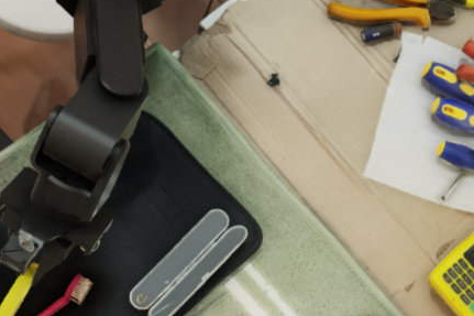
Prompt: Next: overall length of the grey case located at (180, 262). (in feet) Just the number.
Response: 0.5

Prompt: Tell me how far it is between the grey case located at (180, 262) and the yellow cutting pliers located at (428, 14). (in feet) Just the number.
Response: 1.5

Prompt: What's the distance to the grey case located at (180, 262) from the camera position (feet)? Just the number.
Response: 3.8

